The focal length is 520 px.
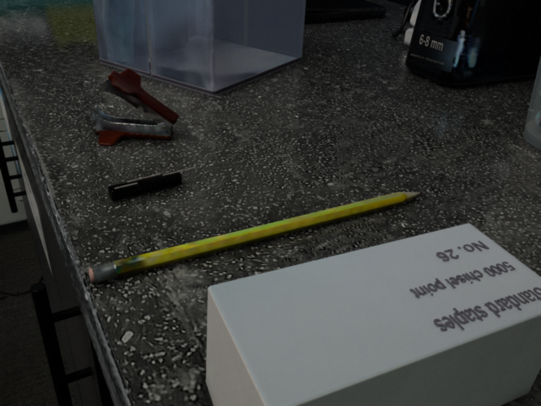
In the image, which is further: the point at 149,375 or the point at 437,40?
the point at 437,40

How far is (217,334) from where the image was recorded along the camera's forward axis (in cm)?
16.5

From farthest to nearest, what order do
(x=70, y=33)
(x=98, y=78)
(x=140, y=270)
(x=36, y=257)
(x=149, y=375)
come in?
(x=36, y=257) > (x=70, y=33) > (x=98, y=78) > (x=140, y=270) > (x=149, y=375)

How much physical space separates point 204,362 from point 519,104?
1.296 feet

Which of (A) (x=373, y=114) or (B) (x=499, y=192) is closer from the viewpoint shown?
(B) (x=499, y=192)

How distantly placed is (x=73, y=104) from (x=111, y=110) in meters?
0.035

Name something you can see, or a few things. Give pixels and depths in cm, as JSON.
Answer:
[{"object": "yellow pencil", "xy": [113, 271], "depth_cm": 23.6}, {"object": "small black rod", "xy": [146, 184], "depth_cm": 30.3}]

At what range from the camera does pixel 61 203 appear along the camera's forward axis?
294 millimetres

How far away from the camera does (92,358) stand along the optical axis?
1.485 ft

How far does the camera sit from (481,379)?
170 mm

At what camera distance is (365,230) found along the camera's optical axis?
0.930 ft

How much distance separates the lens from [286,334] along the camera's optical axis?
15.3 centimetres

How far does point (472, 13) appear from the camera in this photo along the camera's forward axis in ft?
1.515

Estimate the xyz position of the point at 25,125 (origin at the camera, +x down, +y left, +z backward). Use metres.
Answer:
(-0.058, 0.181, -0.385)

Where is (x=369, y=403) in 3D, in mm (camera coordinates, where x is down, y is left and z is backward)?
(57, -28, -148)

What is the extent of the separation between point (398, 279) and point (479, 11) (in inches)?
14.67

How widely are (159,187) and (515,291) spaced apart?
204 mm

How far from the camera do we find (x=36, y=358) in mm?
1285
